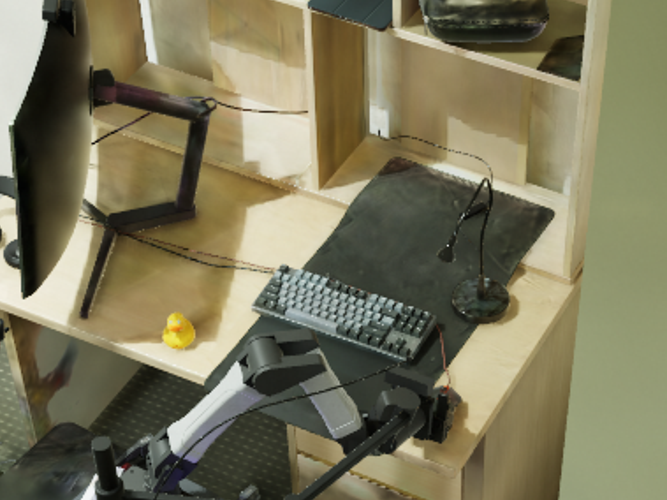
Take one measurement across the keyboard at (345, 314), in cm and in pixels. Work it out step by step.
True span ≈ 35.8 cm
Endpoints: (264, 287), (425, 341)
Span in pixels = sqrt((425 - 264)^2 + (341 - 287)^2) = 170 px
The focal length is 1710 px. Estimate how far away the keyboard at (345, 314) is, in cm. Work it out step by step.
Distance = focal length * true span / span in pixels = 1710 * 35.8 / 170 = 360.1 cm
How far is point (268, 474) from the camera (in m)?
4.214
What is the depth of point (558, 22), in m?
3.341
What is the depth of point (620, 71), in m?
1.957
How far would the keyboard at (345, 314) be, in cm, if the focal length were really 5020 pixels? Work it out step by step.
Distance = focal length * true span / span in pixels = 5020 * 35.8 / 170 = 1057.2 cm
